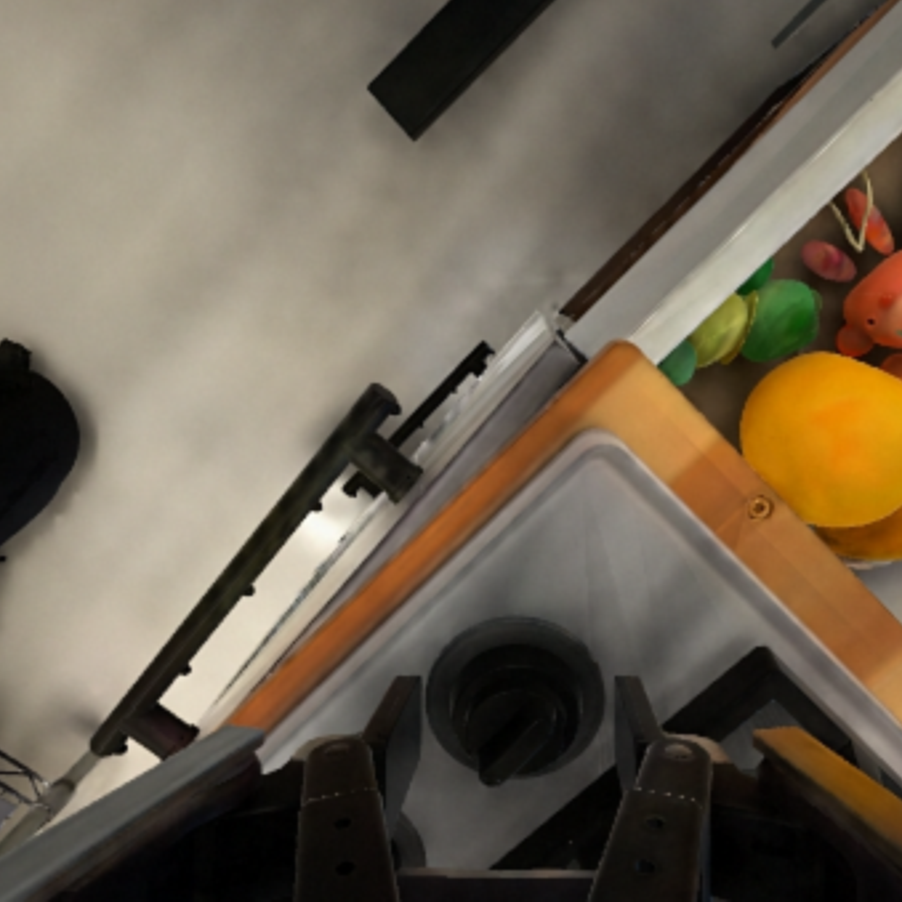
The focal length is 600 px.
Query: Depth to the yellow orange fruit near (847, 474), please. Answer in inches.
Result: 7.4 inches.
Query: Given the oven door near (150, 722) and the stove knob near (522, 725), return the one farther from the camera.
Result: The oven door.
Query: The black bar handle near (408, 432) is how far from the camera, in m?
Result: 0.572 metres.
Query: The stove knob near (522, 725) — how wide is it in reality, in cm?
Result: 3.5 centimetres.
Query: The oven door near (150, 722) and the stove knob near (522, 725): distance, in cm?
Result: 20.0 centimetres.
